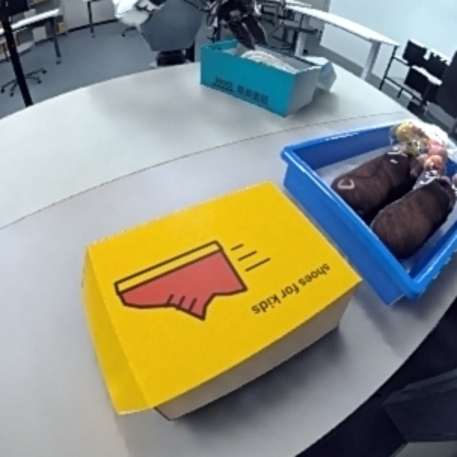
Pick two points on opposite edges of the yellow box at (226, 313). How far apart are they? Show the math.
Actual span ~ 16.1 cm
Edges: (187, 208), (251, 380)
Span in pixels = sqrt((251 - 187)**2 + (380 - 208)**2) = 184 px
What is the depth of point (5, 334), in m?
0.230
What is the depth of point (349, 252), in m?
0.316
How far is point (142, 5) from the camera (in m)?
0.378
